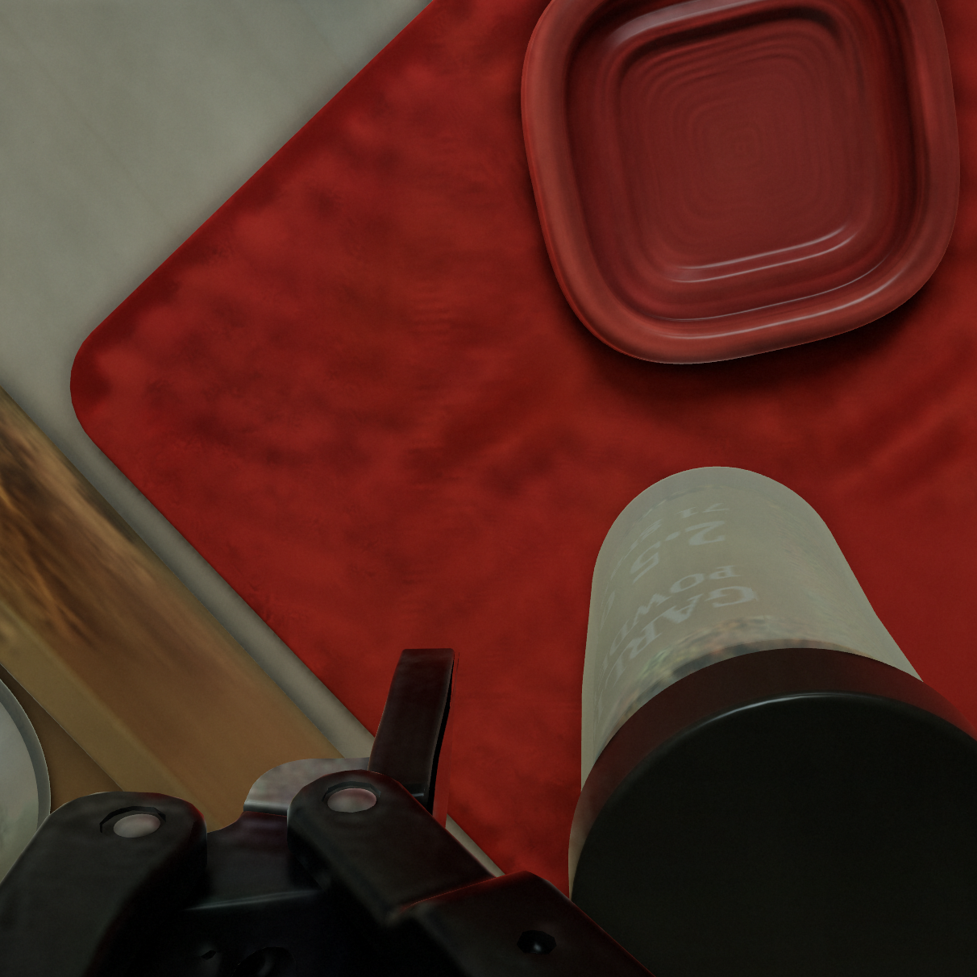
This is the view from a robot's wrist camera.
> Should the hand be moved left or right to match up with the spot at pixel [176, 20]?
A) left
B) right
A
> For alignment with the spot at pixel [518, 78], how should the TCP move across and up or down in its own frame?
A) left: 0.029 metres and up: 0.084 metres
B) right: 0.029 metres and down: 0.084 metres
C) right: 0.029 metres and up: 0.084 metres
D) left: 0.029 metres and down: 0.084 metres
A
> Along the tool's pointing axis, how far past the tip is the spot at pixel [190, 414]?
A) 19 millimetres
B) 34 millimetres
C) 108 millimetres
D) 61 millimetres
D
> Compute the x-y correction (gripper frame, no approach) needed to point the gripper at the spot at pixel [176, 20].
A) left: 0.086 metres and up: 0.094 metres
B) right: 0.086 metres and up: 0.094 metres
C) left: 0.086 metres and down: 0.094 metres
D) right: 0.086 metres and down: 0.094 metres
A
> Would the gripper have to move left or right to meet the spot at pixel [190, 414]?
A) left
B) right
A
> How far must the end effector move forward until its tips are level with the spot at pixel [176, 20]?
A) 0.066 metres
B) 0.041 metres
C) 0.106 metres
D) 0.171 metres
A
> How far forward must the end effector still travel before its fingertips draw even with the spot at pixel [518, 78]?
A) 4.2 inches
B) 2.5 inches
B
